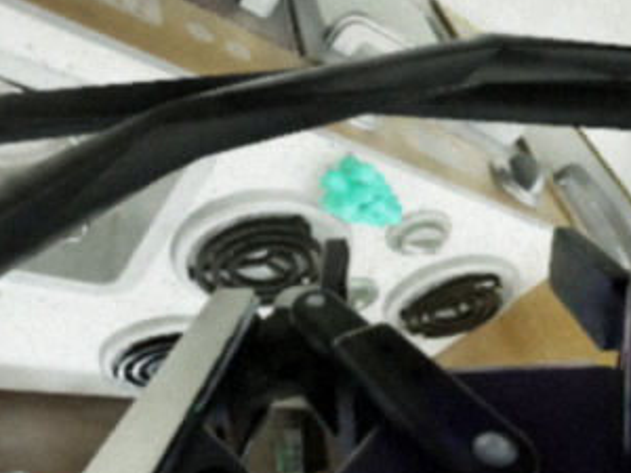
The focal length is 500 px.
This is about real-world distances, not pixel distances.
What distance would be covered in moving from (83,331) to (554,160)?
0.543 m

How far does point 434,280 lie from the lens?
17.22 inches

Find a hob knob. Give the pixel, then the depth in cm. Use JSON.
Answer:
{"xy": [413, 240], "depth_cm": 38.4}

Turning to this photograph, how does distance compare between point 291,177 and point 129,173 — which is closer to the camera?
point 129,173

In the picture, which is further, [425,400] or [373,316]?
[373,316]

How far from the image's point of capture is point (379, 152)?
341mm

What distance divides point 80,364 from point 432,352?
0.362 m

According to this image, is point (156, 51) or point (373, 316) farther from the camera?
point (373, 316)

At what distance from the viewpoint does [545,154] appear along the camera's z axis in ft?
1.964

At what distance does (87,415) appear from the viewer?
1.705ft

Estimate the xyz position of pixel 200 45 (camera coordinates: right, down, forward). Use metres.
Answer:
(-0.068, -0.116, 0.302)

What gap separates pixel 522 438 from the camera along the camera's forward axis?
70 mm

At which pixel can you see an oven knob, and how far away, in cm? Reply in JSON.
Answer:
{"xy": [528, 175], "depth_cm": 43.2}

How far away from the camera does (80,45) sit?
0.801 ft

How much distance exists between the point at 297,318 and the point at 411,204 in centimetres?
27.1

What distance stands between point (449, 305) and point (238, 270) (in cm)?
20.9

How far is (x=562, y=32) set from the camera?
3.013ft

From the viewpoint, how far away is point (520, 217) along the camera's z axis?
0.411 meters

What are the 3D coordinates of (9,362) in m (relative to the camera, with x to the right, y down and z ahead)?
(-0.259, 0.106, 0.461)
